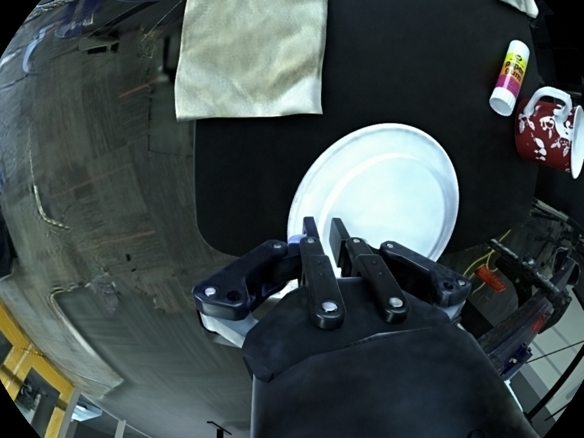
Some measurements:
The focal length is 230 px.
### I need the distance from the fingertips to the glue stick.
0.273 metres

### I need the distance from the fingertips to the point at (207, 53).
0.159 metres

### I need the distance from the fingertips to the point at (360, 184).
0.048 metres

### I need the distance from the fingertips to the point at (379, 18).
0.190 metres

